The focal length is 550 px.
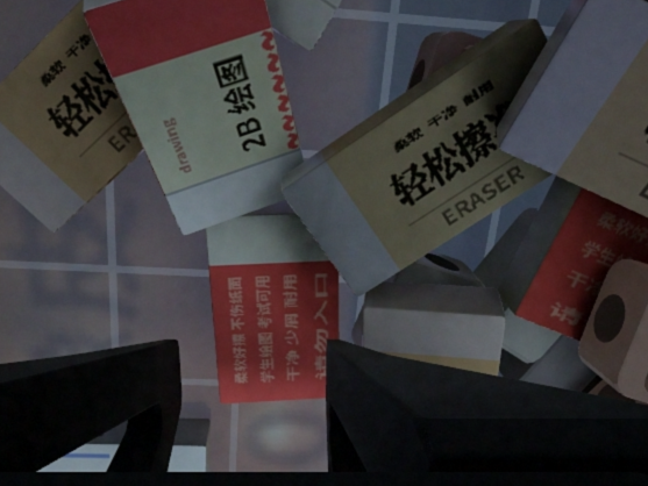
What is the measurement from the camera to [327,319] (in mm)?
120

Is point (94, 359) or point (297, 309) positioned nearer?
point (94, 359)

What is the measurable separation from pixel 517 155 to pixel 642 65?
0.79 inches

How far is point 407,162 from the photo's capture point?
98mm

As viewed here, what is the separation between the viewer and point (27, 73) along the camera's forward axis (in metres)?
0.10

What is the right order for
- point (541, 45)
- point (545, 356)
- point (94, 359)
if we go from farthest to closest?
point (545, 356) → point (541, 45) → point (94, 359)

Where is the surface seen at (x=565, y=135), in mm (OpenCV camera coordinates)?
(36, -16, 84)

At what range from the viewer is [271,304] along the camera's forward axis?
117mm

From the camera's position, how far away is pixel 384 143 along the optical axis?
0.10 m

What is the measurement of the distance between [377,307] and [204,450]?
0.06 meters

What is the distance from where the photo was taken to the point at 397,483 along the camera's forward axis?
0.03m

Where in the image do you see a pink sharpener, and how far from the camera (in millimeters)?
[436,43], 102 millimeters

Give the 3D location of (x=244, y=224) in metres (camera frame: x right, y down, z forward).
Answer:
(-0.016, -0.004, 0.111)

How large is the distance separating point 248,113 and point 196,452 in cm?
8.1

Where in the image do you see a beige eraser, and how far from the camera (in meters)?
[358,193], 0.099 meters

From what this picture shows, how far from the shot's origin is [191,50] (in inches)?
3.44

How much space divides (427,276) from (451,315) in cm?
1.5

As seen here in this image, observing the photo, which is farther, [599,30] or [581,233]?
[581,233]

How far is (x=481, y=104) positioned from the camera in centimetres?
9.5
